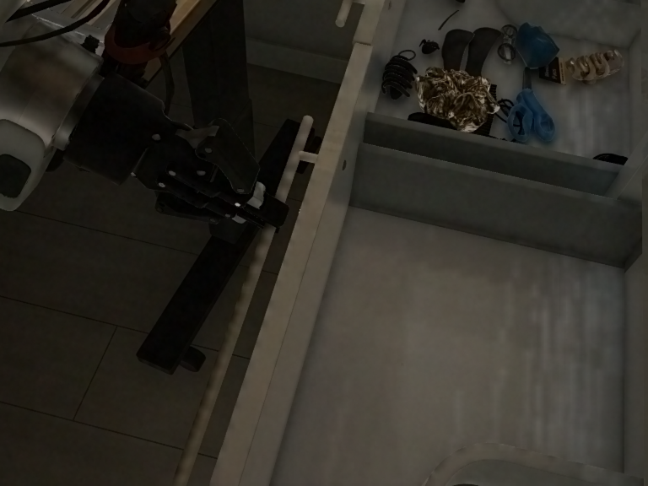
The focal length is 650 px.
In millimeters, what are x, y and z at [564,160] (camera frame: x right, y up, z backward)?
(263, 90, -700)

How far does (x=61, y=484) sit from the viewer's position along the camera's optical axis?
1.164m

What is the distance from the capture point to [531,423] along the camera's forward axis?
2.056ft

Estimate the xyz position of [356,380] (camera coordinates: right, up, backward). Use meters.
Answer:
(0.032, -0.136, -0.645)

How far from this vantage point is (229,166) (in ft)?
1.610

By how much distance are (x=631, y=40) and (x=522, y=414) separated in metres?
0.563

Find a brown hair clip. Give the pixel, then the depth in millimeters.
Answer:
(587, 68), 859 millimeters

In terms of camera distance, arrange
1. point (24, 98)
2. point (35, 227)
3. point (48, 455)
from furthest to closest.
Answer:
point (35, 227) > point (48, 455) > point (24, 98)

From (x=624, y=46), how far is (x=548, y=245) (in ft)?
1.185

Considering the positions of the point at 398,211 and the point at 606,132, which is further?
the point at 606,132

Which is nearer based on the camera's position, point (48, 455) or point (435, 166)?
point (435, 166)

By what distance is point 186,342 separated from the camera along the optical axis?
3.964 ft

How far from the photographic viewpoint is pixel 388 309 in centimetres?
68.6

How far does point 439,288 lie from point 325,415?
0.185 m

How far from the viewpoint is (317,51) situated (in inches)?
64.68

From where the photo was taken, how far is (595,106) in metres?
0.834

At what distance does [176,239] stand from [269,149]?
0.282 metres

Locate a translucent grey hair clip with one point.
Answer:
[509, 48]

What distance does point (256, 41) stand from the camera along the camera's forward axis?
5.430 ft
